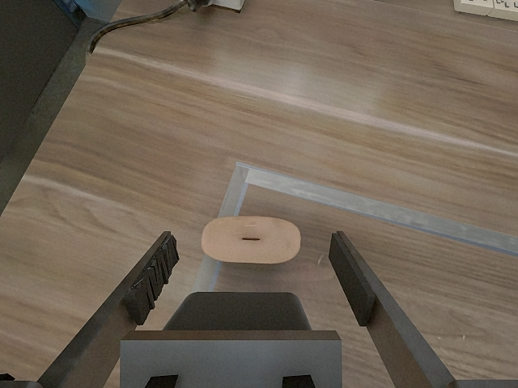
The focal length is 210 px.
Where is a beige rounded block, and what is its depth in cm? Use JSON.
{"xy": [252, 231], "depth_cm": 13.3}
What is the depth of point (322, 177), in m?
0.226
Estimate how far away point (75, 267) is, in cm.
20.6
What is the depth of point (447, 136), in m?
0.236
